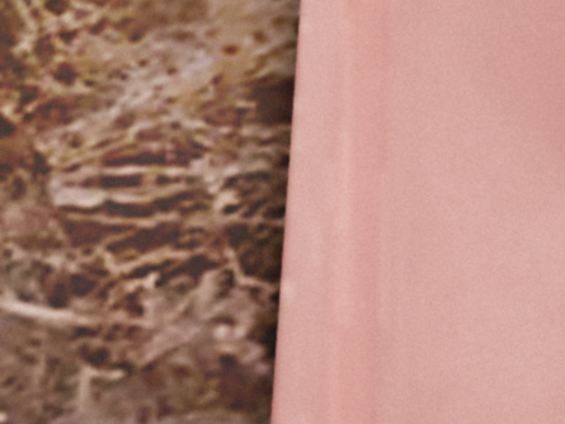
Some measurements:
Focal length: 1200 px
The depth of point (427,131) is 16.9 cm.
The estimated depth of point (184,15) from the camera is 18.7 cm.
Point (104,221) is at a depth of 17.2 cm.
